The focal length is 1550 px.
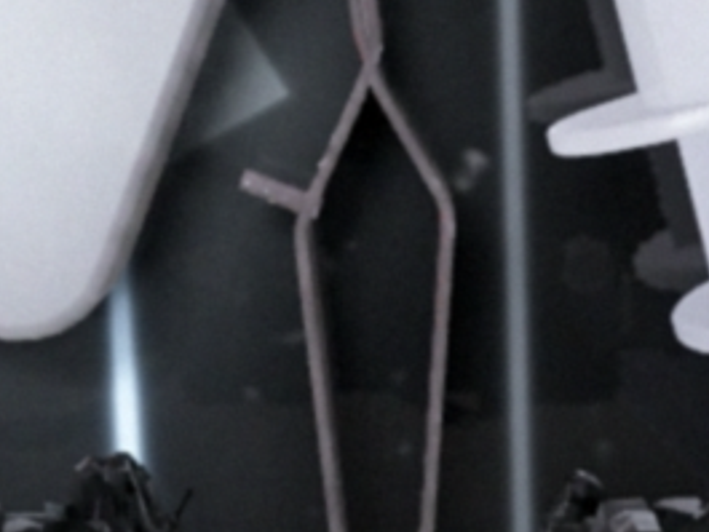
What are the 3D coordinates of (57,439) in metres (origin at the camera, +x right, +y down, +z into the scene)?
(-0.025, 0.015, 0.134)

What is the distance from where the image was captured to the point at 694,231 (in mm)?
128

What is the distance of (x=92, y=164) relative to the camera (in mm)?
120

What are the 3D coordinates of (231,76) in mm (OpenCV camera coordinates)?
(-10, -16, 127)

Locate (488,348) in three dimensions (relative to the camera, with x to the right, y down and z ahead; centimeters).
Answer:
(1.1, 0.7, 13.1)

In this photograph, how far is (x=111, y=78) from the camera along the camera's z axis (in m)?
0.118

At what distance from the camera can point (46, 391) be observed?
13.3 cm

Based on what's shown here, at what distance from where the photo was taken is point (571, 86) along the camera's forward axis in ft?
0.413

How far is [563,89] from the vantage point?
0.126 m

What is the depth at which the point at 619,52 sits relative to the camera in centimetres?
12.5

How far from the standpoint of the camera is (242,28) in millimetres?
126

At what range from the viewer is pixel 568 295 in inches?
5.10
